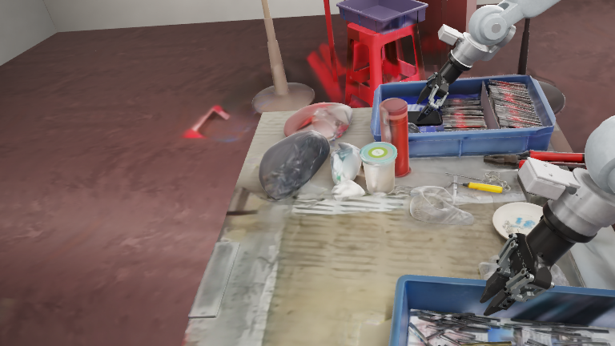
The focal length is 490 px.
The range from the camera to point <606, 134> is 0.56 m.
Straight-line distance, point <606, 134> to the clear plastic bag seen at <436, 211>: 0.49 m.
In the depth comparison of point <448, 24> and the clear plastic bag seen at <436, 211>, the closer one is the clear plastic bag seen at <436, 211>.
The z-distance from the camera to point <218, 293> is 0.96 m.
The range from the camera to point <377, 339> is 0.84 m.
